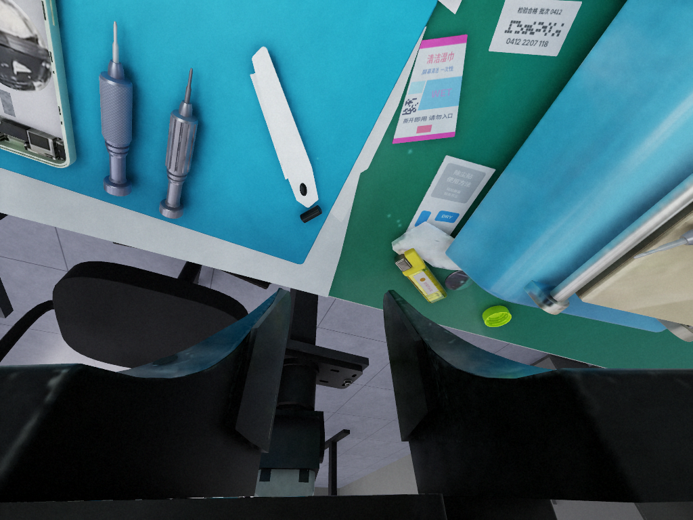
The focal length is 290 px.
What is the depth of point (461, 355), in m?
0.074
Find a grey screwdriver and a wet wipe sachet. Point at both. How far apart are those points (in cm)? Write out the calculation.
Grey screwdriver: at (185, 149), depth: about 20.0 cm
Wet wipe sachet: at (432, 74), depth: about 18.5 cm
Difference across the image: about 17.2 cm
Depth difference = 20.0 - 18.5 = 1.5 cm
Distance = sqrt(difference across the image^2 + depth difference^2) = sqrt(17.2^2 + 1.5^2) = 17.3 cm
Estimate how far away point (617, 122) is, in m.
0.148
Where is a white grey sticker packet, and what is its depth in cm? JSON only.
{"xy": [452, 184], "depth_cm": 24.0}
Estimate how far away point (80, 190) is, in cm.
23.4
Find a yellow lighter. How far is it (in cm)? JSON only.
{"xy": [426, 286], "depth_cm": 31.2}
